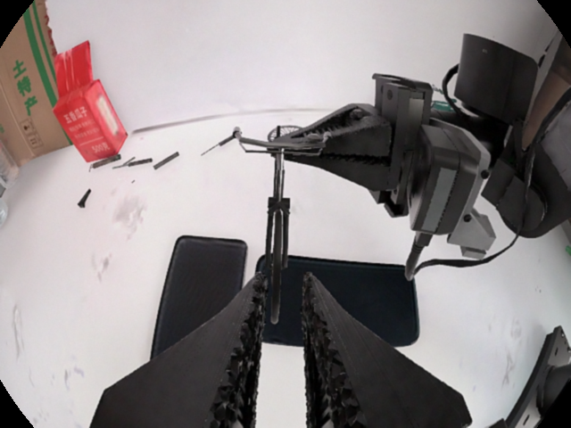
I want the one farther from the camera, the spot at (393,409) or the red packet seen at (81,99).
The red packet seen at (81,99)
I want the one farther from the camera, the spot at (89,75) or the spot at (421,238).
The spot at (89,75)
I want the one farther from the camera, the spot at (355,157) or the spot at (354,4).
The spot at (354,4)
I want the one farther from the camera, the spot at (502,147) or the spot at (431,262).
The spot at (431,262)
